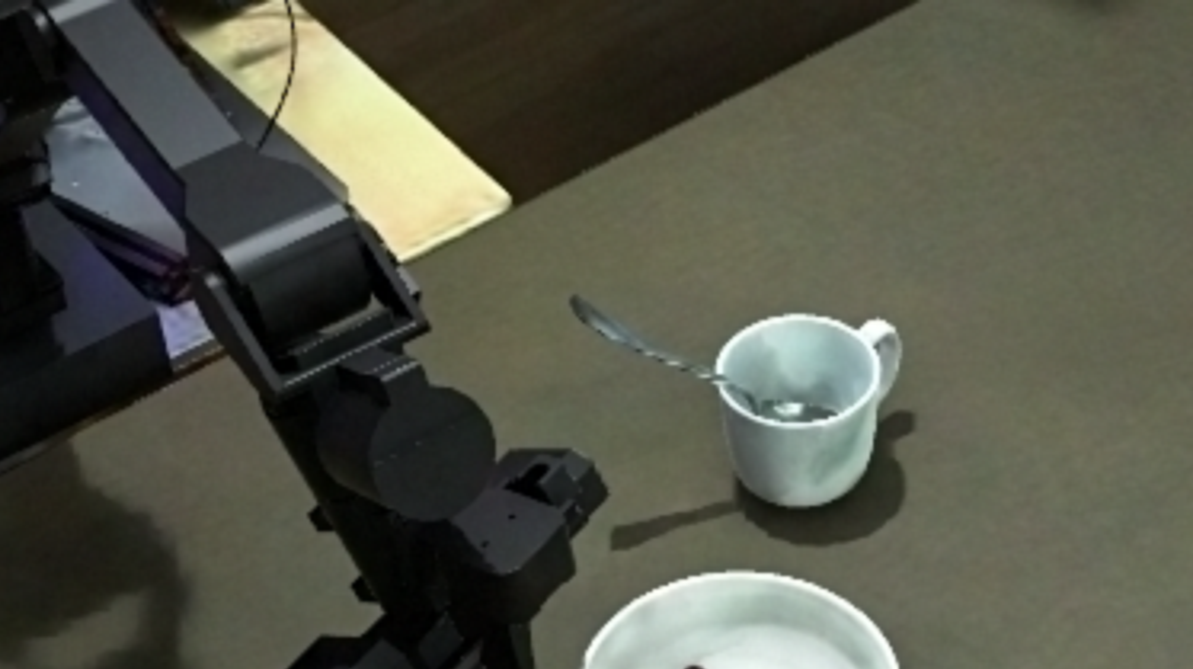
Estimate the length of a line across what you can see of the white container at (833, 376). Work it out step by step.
Physical size ~ 10.6 cm
Edges: (809, 317), (809, 504)
Size in pixels = 504 - 317 = 187 px
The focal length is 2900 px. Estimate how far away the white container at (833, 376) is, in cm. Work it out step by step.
Distance = focal length * physical size / size in pixels = 2900 * 10.6 / 187 = 164.4 cm
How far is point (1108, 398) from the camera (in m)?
1.675
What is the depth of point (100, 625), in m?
1.571
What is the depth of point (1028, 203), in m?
1.799
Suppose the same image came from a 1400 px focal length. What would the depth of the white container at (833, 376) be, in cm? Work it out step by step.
Distance = focal length * physical size / size in pixels = 1400 * 10.6 / 187 = 79.4 cm
